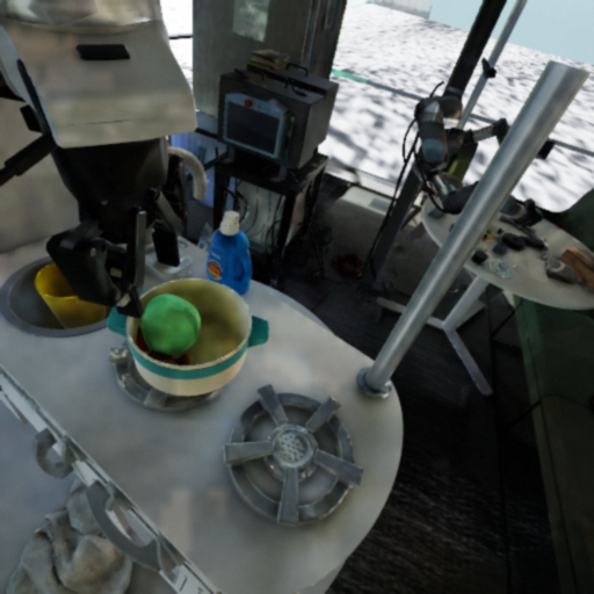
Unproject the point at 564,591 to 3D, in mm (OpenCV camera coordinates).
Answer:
(858, 944, 1133)

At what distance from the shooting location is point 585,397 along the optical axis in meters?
1.597

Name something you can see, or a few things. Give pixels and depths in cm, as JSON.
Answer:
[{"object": "green toy", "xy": [167, 312], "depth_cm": 35.9}, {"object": "blue bottle", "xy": [227, 250], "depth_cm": 45.5}]

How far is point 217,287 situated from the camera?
0.411 metres

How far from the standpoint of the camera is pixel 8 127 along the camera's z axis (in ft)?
1.395

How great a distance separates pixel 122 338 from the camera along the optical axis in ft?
1.415

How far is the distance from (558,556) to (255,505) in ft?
4.795

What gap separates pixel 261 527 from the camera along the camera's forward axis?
31.7 cm

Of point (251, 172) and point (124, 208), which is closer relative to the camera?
point (124, 208)

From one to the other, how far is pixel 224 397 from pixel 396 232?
5.916 feet

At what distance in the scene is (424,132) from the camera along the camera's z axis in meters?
1.344

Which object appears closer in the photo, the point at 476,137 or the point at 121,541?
the point at 121,541

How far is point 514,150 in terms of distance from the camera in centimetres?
24.8

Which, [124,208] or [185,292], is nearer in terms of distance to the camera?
[124,208]

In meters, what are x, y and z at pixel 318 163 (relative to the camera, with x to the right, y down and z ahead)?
(0.127, -0.791, 2.084)

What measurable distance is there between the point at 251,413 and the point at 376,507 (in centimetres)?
15.5

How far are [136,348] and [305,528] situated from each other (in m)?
0.226

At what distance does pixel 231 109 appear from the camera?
162.7 cm
